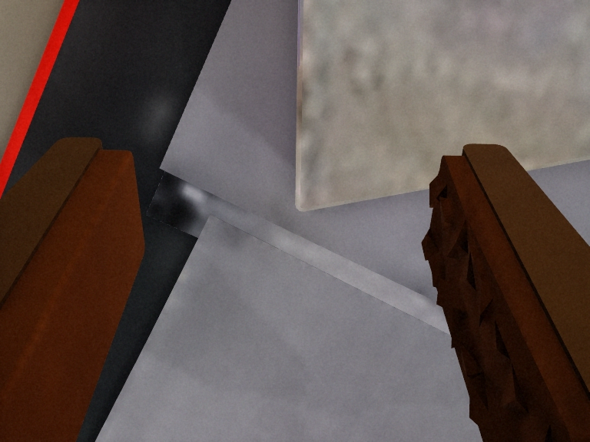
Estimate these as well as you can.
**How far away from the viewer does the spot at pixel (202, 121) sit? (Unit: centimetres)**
12.9

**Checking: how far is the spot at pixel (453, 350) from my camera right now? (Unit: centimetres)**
13.6

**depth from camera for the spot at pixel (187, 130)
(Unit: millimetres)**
129

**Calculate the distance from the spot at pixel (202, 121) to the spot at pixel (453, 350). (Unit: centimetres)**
7.3

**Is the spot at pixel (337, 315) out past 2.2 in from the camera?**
Yes

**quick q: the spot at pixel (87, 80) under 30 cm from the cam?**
Yes

